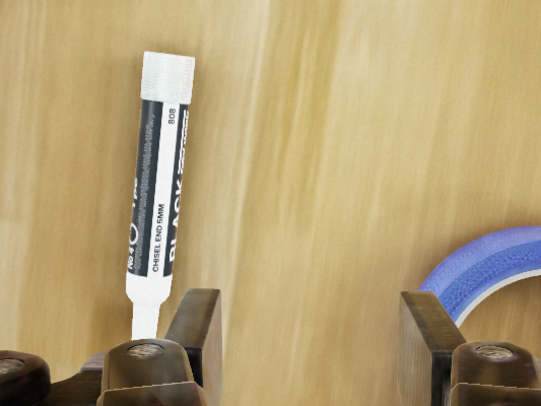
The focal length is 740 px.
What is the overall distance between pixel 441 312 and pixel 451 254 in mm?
156

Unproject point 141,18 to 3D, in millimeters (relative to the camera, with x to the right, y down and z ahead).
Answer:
(-48, -68, 277)

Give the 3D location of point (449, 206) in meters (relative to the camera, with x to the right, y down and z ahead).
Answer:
(0.069, 0.001, 0.285)

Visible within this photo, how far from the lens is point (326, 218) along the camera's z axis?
0.941 ft

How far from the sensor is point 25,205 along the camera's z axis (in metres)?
0.289

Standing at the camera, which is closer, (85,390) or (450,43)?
(85,390)

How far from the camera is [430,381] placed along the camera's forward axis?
116 millimetres

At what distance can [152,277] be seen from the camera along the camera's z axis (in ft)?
0.901

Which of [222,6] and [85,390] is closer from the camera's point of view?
[85,390]

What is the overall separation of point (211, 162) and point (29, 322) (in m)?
0.096

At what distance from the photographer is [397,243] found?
287 millimetres

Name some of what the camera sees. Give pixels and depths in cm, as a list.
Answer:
- marker (157, 208): 27.0 cm
- blue tape roll (511, 252): 26.1 cm

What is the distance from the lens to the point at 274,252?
289 millimetres

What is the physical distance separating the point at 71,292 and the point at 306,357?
96 mm

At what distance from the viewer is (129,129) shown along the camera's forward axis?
284mm

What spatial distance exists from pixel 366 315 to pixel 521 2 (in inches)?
5.18

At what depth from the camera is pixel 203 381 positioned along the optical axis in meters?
0.117

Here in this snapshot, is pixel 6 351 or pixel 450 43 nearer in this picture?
pixel 6 351
